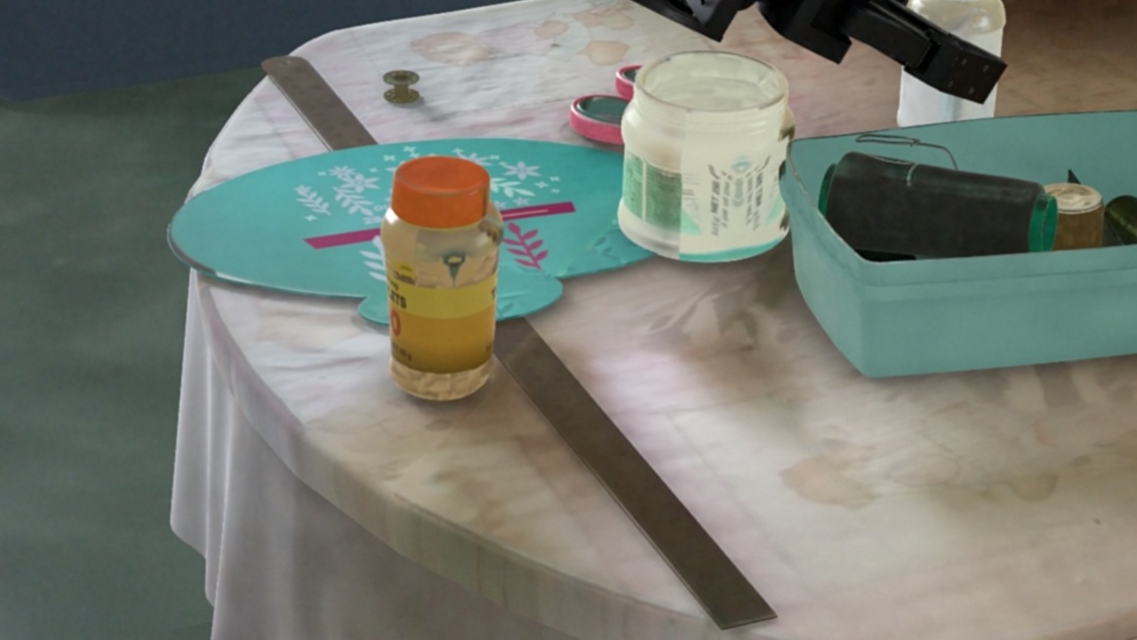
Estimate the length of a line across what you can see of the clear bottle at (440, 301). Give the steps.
True size ≈ 5.2 cm
Edges: (388, 305), (496, 298)
Size in pixels = √((496 − 388)² + (305 − 298)²) = 108 px
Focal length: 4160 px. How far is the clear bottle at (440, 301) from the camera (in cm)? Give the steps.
Depth = focal length × true size / size in pixels = 4160 × 5.2 / 108 = 200.3 cm
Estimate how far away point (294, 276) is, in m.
2.107
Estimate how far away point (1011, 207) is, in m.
2.035
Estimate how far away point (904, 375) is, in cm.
203.3
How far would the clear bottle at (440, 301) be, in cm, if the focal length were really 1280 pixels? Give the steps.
Depth = focal length × true size / size in pixels = 1280 × 5.2 / 108 = 61.6 cm
